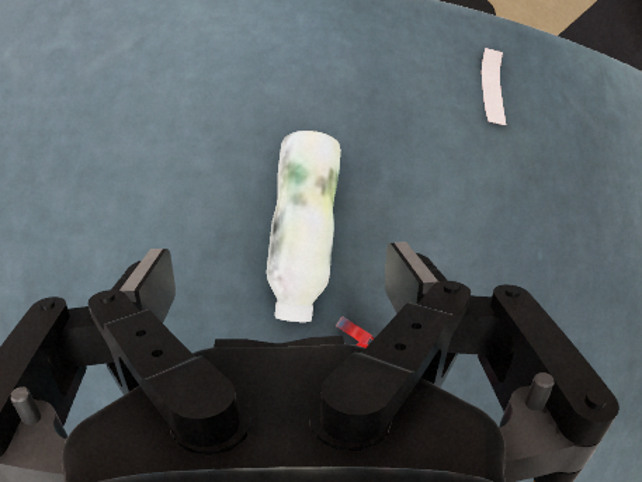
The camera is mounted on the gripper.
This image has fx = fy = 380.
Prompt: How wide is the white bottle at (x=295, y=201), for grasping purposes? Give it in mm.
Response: 35

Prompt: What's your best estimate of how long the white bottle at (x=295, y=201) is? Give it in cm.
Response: 10.3

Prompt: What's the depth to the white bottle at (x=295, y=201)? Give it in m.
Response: 0.222

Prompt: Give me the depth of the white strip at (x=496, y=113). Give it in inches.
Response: 11.1

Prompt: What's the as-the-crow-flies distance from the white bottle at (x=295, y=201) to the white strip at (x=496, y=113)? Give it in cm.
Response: 19.0

